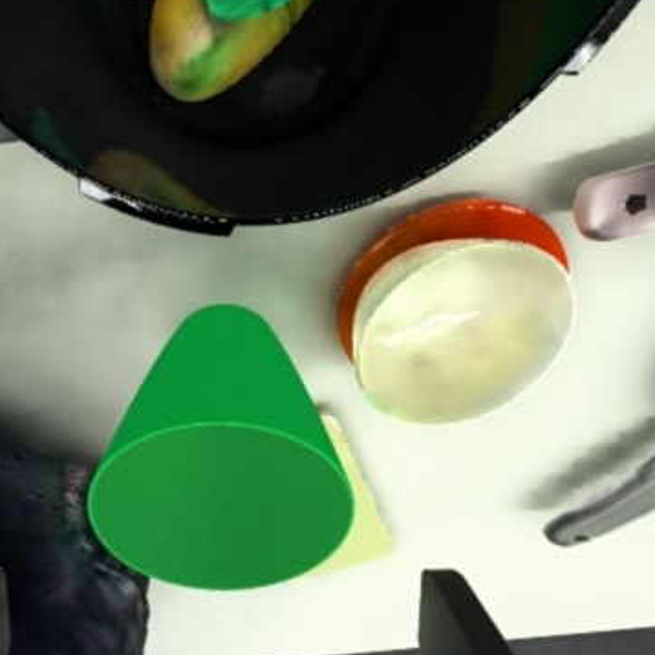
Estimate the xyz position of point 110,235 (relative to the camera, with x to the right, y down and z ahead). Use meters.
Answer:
(-0.095, -0.042, 0.123)

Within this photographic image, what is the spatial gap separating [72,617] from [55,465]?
0.09 m

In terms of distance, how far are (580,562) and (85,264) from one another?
39.1cm

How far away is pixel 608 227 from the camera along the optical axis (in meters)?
0.15

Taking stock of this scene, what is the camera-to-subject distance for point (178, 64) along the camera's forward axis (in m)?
0.07

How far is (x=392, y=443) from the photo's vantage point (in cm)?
24.0

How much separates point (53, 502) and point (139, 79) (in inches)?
6.92

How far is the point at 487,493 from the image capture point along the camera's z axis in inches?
11.22

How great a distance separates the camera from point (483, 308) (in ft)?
0.60

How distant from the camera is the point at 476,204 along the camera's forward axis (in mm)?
151

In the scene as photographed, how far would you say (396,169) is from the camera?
0.07 m

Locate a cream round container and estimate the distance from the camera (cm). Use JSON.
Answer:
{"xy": [476, 311], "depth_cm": 18.5}

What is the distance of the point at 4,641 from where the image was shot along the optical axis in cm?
7.0

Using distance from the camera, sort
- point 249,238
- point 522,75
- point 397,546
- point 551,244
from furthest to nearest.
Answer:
point 397,546 → point 551,244 → point 249,238 → point 522,75

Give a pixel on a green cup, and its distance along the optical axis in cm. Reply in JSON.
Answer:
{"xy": [238, 505], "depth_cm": 15.0}

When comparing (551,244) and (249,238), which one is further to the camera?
(551,244)

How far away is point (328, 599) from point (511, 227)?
11.95 inches

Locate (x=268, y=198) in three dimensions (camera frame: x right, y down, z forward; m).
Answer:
(-0.014, -0.030, 0.069)

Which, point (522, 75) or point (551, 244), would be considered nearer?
point (522, 75)
